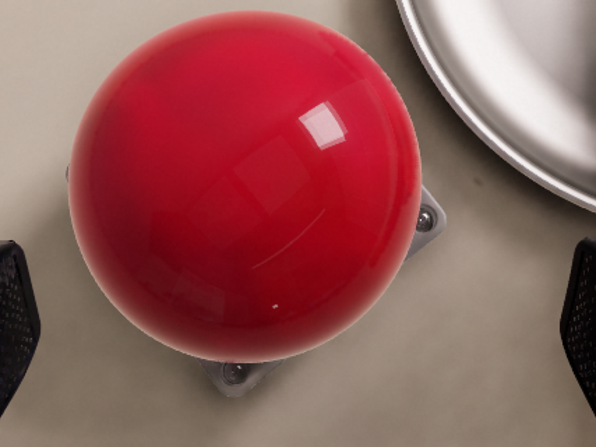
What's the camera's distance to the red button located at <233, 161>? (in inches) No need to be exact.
Maybe 5 inches.

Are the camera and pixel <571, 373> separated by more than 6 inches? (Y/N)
Y

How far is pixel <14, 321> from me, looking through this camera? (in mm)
About 116 millimeters from the camera.

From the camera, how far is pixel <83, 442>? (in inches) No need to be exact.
I'd estimate 8 inches.

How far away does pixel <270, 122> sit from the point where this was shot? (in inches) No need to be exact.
Estimated at 5 inches.

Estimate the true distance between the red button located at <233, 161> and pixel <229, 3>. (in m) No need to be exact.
~0.11 meters

